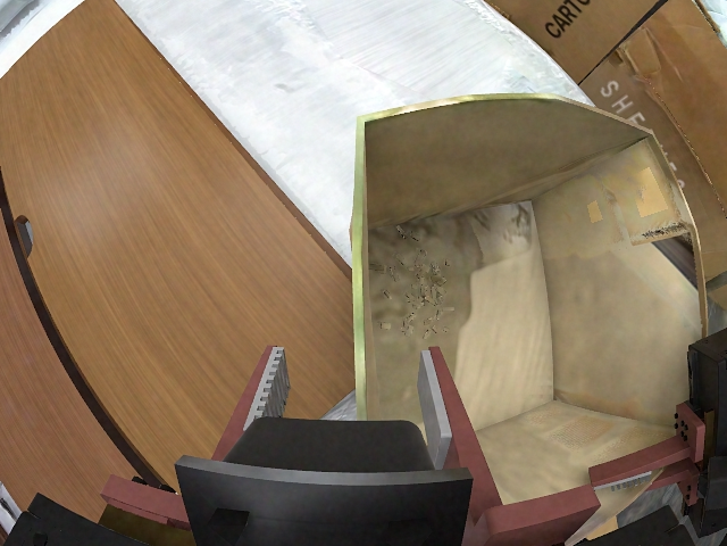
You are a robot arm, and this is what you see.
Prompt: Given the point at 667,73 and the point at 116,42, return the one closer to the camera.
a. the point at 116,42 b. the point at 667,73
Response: a. the point at 116,42

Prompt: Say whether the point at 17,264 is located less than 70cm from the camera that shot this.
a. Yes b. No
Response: a. Yes

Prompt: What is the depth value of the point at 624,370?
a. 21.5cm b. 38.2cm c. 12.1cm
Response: a. 21.5cm

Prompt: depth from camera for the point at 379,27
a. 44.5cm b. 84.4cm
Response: a. 44.5cm

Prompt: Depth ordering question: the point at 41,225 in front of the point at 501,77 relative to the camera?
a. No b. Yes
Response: b. Yes

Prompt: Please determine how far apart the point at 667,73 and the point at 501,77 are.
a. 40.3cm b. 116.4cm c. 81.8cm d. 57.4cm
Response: d. 57.4cm

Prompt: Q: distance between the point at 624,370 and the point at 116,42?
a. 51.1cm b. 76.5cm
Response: b. 76.5cm

